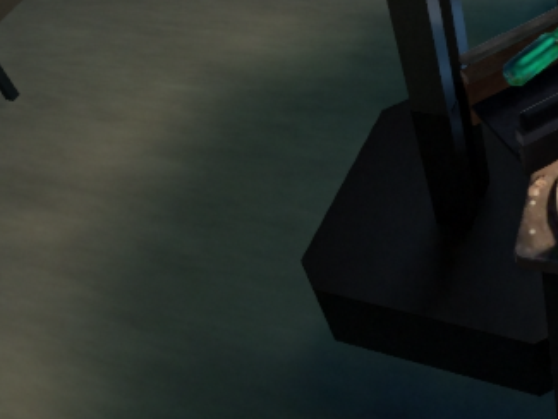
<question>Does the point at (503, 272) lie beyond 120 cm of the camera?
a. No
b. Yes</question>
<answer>b. Yes</answer>
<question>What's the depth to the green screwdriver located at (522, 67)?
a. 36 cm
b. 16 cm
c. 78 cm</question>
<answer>c. 78 cm</answer>
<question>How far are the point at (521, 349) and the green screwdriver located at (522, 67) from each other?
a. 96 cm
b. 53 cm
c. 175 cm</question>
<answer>a. 96 cm</answer>
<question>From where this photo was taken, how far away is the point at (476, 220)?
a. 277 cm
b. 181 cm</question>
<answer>b. 181 cm</answer>
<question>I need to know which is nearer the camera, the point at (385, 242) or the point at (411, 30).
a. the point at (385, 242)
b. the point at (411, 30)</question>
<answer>b. the point at (411, 30)</answer>
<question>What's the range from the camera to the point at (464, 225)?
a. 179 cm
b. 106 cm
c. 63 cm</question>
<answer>a. 179 cm</answer>
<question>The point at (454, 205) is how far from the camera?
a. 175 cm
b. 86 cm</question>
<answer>a. 175 cm</answer>
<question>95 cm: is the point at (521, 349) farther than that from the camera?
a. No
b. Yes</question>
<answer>b. Yes</answer>
